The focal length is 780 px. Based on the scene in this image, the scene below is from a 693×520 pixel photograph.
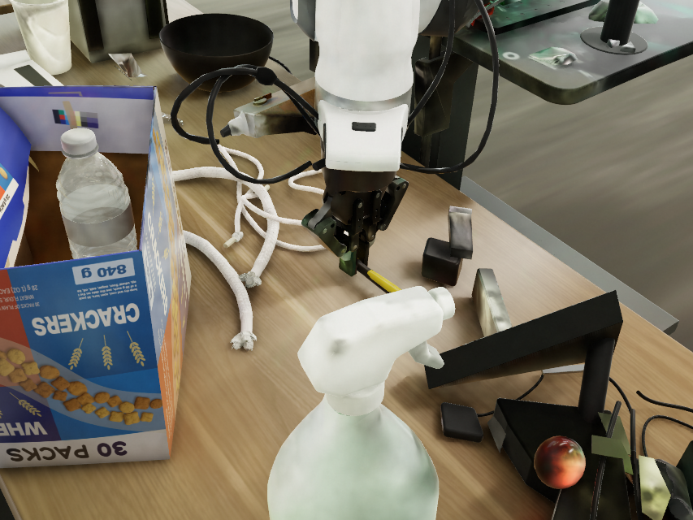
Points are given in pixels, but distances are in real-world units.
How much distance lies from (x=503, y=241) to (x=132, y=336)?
495 mm

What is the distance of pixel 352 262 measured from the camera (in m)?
0.825

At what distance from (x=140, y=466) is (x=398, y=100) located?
1.261 ft

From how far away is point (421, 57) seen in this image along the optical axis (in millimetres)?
1144

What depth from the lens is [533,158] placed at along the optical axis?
7.254 ft

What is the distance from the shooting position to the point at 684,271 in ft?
6.025

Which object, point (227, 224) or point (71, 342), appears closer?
point (71, 342)

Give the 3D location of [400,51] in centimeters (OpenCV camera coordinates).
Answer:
(4.5, -17.4, 64.7)

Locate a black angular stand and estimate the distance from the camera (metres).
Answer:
(573,335), 0.661 metres

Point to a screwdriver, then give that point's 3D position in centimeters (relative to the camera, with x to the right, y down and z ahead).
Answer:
(376, 280), at (3.2, 2.2, 81.9)

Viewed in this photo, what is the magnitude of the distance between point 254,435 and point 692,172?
1.876 m

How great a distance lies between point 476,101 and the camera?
2465mm

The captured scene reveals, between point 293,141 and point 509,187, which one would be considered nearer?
point 293,141

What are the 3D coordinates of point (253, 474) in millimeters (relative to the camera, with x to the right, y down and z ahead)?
(-78, 181, 658)

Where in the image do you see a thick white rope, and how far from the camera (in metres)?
(226, 267), 0.844 metres

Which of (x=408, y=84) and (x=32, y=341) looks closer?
(x=32, y=341)

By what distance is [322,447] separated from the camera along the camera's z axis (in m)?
0.483

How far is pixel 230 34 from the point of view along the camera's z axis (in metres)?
1.249

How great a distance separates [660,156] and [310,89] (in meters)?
1.766

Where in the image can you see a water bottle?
(88, 229)

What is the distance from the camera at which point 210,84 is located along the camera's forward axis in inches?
45.15
